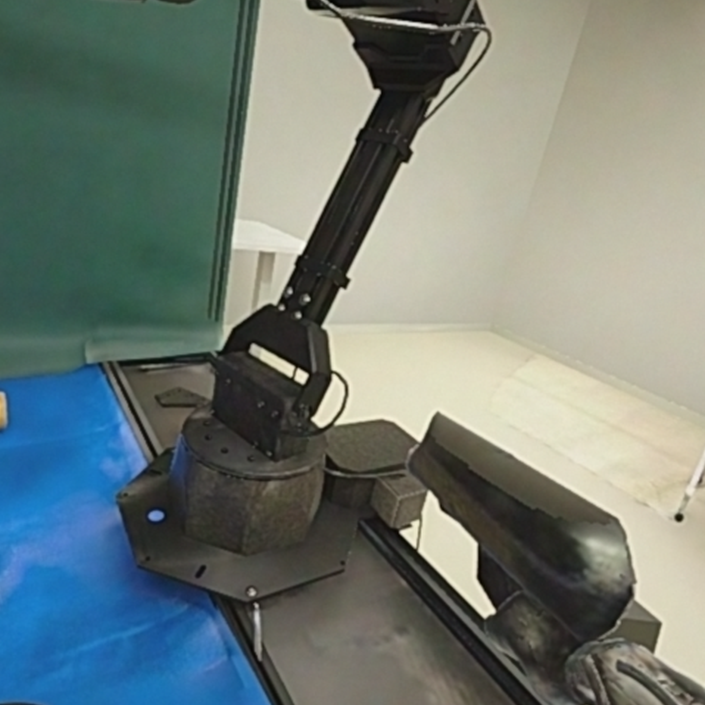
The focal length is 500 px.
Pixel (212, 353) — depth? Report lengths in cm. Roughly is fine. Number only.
79
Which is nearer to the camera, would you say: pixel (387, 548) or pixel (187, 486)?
pixel (187, 486)
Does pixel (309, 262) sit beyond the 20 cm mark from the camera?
Yes
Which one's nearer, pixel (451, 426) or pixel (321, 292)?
pixel (451, 426)
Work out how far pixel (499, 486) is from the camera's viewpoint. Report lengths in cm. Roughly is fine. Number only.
18
